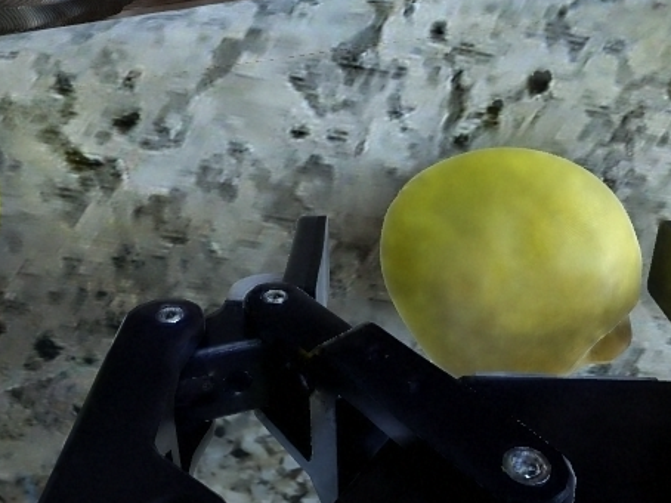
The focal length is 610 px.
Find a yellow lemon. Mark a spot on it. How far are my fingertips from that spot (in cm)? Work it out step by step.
Where the fingertips would meet: pixel (482, 229), depth ≈ 17.2 cm
Yellow lemon: pixel (543, 250), depth ≈ 13.0 cm
Ahead = object depth - fingertip depth = 13.0 - 17.2 = -4.2 cm
Right of the fingertips ≈ 0.5 cm
Down from the fingertips ≈ 0.2 cm
Straight-line distance = √(ahead² + right² + down²) = √((-4.2)² + 0.5² + 0.2²) = 4.2 cm
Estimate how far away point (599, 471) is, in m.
0.080
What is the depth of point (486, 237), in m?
0.133
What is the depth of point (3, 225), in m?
0.192
